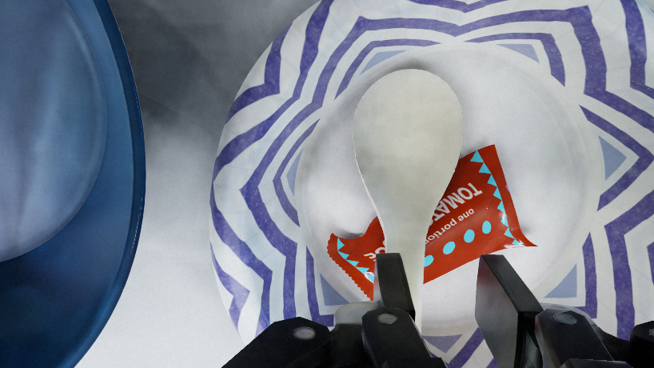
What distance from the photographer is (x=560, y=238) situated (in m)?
0.20

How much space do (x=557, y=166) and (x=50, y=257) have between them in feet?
0.57

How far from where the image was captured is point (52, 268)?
18.4cm

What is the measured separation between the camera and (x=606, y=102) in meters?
0.17

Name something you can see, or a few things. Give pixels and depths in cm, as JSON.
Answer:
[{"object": "spoon", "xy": [411, 149], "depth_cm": 19.2}]

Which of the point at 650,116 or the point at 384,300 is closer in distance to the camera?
the point at 384,300

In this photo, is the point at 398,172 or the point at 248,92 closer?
the point at 248,92

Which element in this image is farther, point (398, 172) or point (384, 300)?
point (398, 172)

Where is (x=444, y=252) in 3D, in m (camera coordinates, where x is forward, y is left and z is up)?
(0.199, -0.041, -0.024)

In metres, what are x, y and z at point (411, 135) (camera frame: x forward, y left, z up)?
(0.192, -0.028, 0.016)

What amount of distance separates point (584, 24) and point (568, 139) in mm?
55

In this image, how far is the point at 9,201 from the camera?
198 millimetres

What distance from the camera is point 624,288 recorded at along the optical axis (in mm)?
183

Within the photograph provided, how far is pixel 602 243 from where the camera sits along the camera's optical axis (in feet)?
0.63

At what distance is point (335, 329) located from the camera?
13.2 centimetres

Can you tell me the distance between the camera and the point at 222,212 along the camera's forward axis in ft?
0.54

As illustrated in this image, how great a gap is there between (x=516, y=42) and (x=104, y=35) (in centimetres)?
11.4

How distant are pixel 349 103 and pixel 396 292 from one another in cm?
7.3
